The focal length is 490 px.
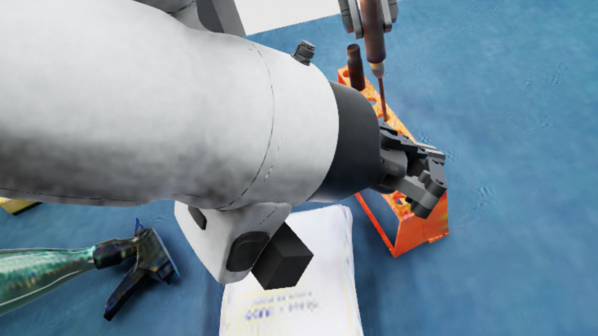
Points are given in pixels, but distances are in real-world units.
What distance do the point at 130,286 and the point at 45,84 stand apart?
373 millimetres

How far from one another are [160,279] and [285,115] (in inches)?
13.20

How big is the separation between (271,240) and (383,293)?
0.660 ft

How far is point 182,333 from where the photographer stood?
1.524ft

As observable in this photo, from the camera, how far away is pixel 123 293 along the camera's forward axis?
48.3cm

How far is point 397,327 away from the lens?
42.4 cm

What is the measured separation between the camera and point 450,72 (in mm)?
606

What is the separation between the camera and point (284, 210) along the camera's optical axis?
0.842ft

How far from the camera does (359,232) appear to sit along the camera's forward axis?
0.49 meters

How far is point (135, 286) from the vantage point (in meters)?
0.49

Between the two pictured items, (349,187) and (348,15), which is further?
(348,15)

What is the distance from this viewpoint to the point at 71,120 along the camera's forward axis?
0.16m

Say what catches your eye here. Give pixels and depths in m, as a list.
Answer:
- green spray bottle [6, 294]: 0.479 m

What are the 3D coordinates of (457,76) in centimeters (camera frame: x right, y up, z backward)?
(19.2, 11.1, -59.9)

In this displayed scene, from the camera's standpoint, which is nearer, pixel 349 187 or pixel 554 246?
pixel 349 187

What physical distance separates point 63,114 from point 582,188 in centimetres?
46.6

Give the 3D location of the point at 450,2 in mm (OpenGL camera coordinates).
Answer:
(213, 235, -696)

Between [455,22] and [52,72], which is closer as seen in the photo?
[52,72]
